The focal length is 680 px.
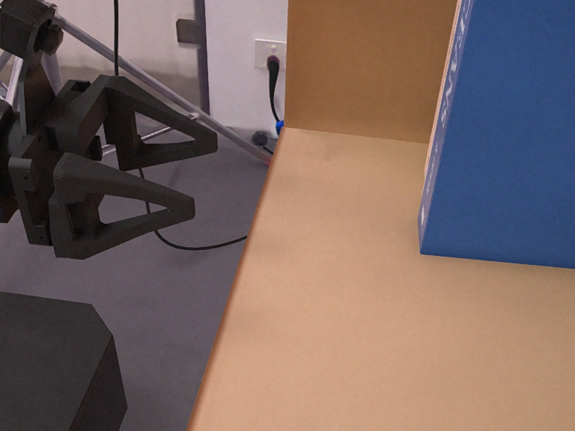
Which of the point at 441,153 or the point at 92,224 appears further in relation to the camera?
the point at 441,153

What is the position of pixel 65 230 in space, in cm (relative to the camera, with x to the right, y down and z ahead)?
(-13.0, 0.9, 39.8)

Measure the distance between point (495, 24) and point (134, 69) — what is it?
4.489ft

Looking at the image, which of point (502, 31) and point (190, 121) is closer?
point (502, 31)

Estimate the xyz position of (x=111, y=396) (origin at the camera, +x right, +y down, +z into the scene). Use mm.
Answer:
(-304, 315, 1178)

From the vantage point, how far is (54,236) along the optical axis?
0.403 meters

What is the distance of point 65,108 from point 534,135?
29.3 cm

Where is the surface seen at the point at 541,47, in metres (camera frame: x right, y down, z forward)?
(0.144, -0.095, 0.386)

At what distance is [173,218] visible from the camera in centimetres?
40.6

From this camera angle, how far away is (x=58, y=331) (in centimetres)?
114.6

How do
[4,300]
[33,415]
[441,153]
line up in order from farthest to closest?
[4,300]
[33,415]
[441,153]

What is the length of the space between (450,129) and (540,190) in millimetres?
78

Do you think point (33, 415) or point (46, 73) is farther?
point (46, 73)

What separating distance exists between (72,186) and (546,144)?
0.943 ft

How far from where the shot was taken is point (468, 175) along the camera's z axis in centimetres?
44.7

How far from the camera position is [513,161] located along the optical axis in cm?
43.6

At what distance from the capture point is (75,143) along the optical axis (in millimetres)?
412

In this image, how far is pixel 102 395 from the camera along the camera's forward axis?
1130 millimetres

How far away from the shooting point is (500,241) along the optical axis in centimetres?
47.9

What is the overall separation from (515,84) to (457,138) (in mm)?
49

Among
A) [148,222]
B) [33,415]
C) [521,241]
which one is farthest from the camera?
[33,415]

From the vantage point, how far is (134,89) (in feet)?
1.487

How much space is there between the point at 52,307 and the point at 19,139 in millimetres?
839
